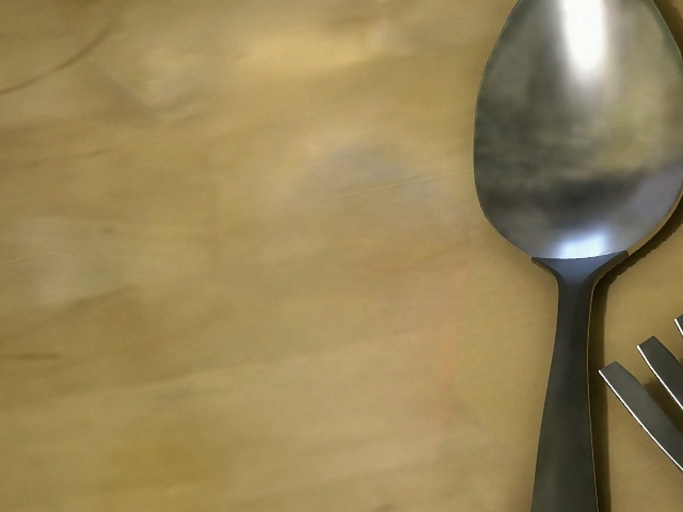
Looking at this photo, what's the depth of the spot at (314, 326)? Tell me briefly.
Answer: It's roughly 61.5 cm from the lens.
distance camera the silver spoon located at (584, 114)
Tell me briefly.
Answer: Approximately 62.5 cm.
If I'm looking through this camera, how far away is the spot at (604, 42)? Tell me briefly.
Answer: Close to 62.7 cm.
camera to the spot at (344, 461) distance pls
Tell me briefly.
Answer: That's 59.4 cm.
I need to know: is the spot at (72, 241) over 28 cm from the camera? Return a boolean.
Answer: true
Find the distance between the spot at (343, 14) and the camera. Tell me briefly.
Answer: Looks like 66.5 cm.
How far back from the lens is the spot at (248, 429)? Tell me briefly.
Answer: Maybe 60.3 cm.
